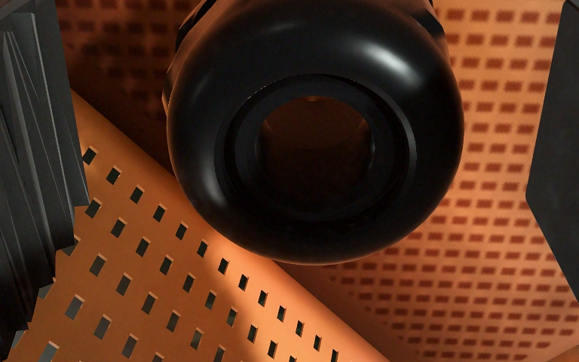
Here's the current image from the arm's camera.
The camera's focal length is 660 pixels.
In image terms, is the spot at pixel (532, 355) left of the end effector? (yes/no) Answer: no
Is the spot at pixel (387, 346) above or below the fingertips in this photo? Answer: below
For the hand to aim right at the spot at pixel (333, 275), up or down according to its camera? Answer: down
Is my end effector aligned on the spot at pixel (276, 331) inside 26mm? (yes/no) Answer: no
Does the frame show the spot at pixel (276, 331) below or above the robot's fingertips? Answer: below
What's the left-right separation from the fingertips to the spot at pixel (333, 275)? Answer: right by 7mm
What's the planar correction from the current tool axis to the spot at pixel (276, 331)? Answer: left by 5mm / down by 65mm
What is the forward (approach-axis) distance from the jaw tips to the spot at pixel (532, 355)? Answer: 43mm
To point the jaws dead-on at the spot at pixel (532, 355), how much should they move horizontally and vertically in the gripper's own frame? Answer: right by 57mm / down by 86mm
